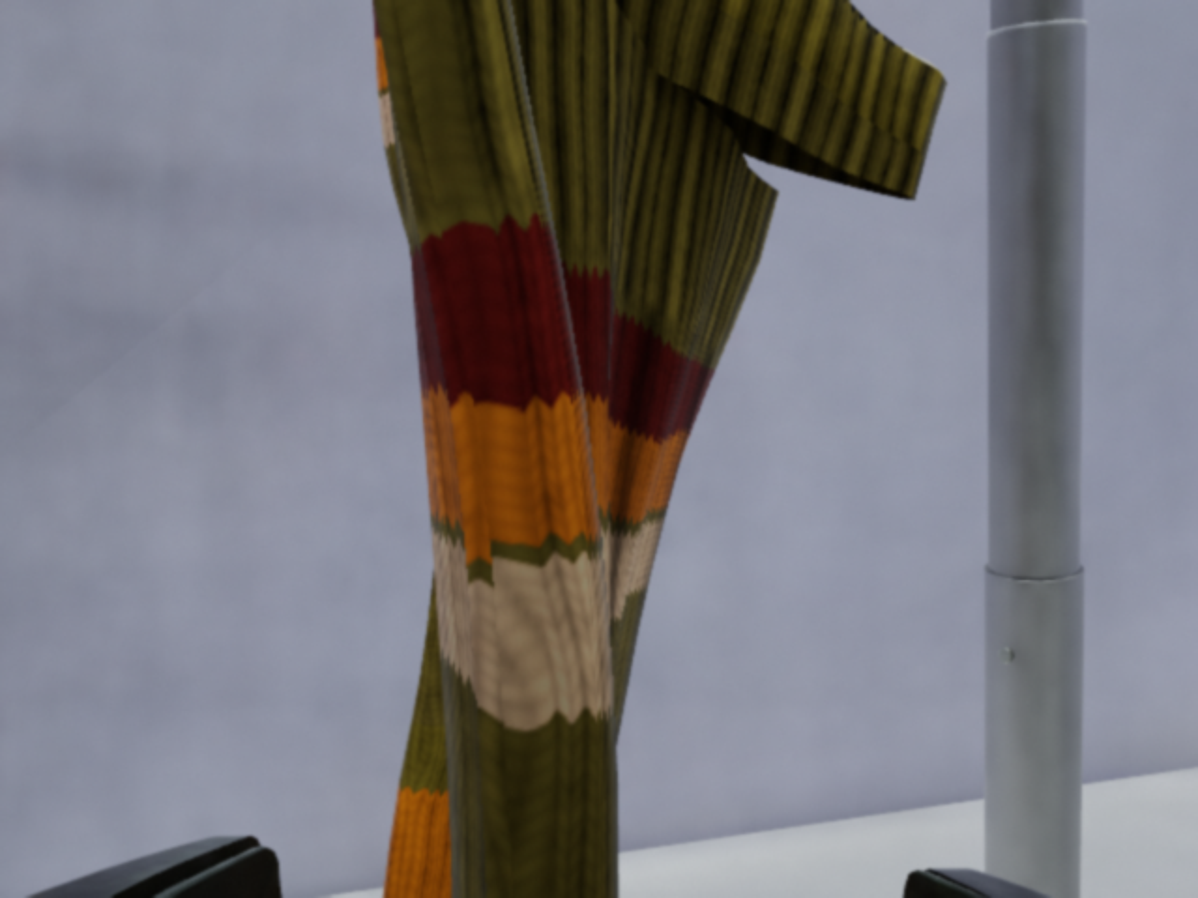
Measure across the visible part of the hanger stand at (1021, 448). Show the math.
Physical size ≈ 2.1 cm
Edges: (988, 448), (1081, 449)
Size in the image = √((1081 - 988)² + (449 - 448)²) = 93 px
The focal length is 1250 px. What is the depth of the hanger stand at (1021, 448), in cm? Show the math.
Depth = focal length × physical size / size in the image = 1250 × 2.1 / 93 = 28.2 cm
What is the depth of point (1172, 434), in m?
0.685
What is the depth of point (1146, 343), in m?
0.670
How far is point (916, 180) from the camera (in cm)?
10.2
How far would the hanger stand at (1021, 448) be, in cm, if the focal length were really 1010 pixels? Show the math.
Depth = focal length × physical size / size in the image = 1010 × 2.1 / 93 = 22.8 cm
